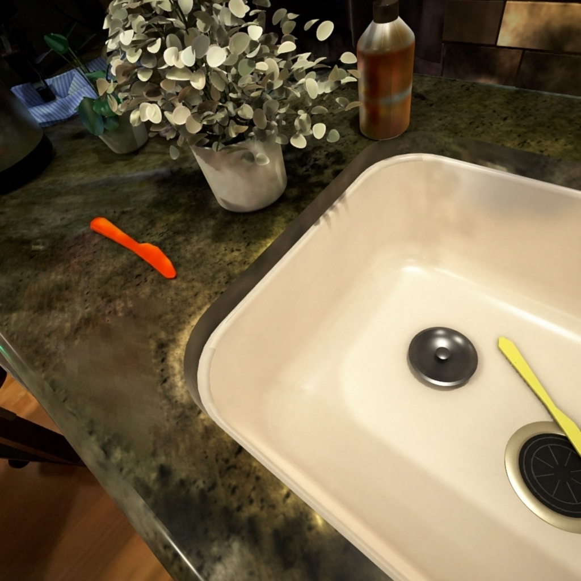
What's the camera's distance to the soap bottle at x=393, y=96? It's about 428 millimetres away.
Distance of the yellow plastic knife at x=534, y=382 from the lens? Its depth is about 469 millimetres.
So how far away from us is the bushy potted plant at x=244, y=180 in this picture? The bushy potted plant at x=244, y=180 sits about 399 millimetres away.
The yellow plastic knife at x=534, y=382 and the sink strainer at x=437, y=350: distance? Best guess: 120 millimetres.
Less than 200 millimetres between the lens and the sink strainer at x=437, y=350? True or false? false
